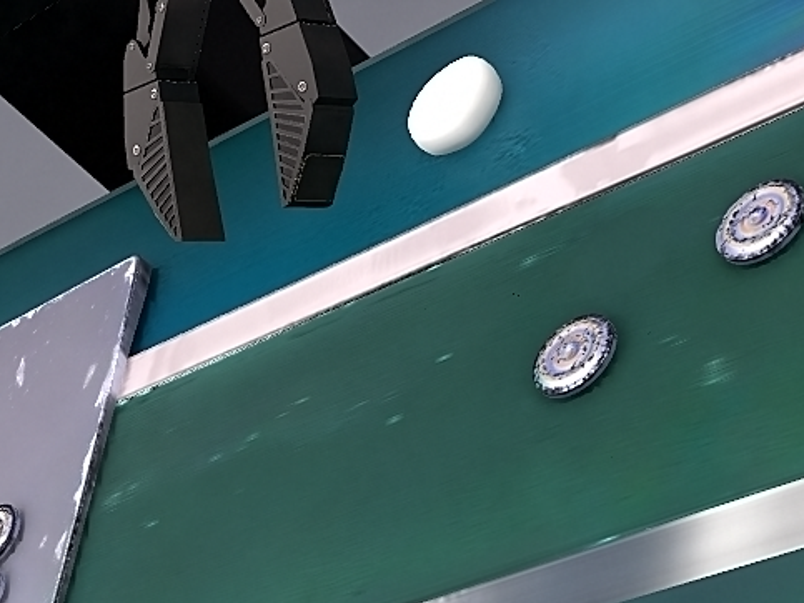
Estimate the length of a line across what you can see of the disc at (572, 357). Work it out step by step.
Physical span ≈ 4.7 cm
Opposite edges: (539, 391), (609, 321)
Span in the image = √((609 − 539)² + (391 − 321)²) = 99 px
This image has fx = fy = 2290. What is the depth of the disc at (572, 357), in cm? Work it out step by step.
Distance from the camera = focal length × physical span ÷ span in the image = 2290 × 4.7 ÷ 99 = 108.7 cm
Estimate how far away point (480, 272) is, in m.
1.217
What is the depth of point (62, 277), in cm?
158.4
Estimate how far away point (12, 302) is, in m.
1.617
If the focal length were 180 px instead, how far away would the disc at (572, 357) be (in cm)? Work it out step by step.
Distance from the camera = focal length × physical span ÷ span in the image = 180 × 4.7 ÷ 99 = 8.5 cm
